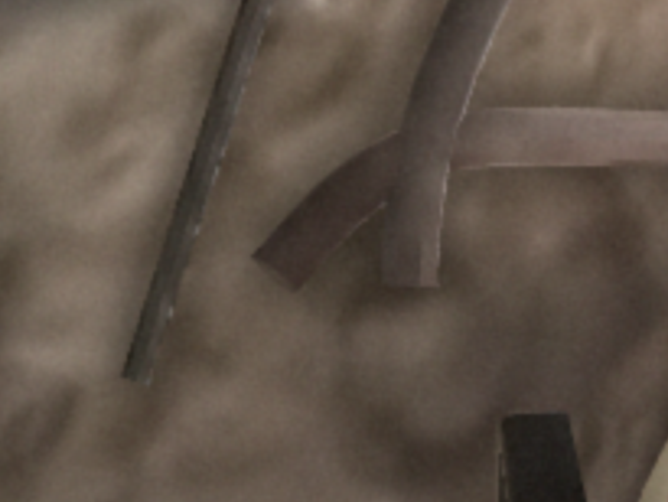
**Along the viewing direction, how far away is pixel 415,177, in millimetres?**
About 340 millimetres.

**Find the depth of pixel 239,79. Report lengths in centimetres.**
About 34.1 centimetres.

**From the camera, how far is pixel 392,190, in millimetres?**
About 343 millimetres.

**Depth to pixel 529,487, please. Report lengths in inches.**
About 5.6 inches.

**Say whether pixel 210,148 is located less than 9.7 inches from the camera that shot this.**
No.

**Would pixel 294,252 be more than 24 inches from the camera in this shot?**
No.

